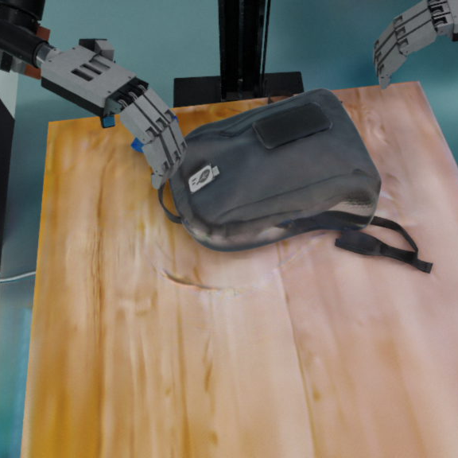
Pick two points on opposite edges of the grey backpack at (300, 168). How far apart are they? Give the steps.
Real size ≈ 33.6 cm
Opposite edges: (294, 235), (309, 90)
Apparent size = √((309 − 294)² + (235 − 90)²) = 146 px
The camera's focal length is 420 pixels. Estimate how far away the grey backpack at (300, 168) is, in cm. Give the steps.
Distance from the camera = focal length × real size / apparent size = 420 × 33.6 / 146 = 96.7 cm
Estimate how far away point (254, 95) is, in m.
1.566
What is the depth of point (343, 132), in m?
0.910
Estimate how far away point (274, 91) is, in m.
1.132
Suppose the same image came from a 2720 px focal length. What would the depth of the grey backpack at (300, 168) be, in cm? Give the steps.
Distance from the camera = focal length × real size / apparent size = 2720 × 33.6 / 146 = 626.0 cm
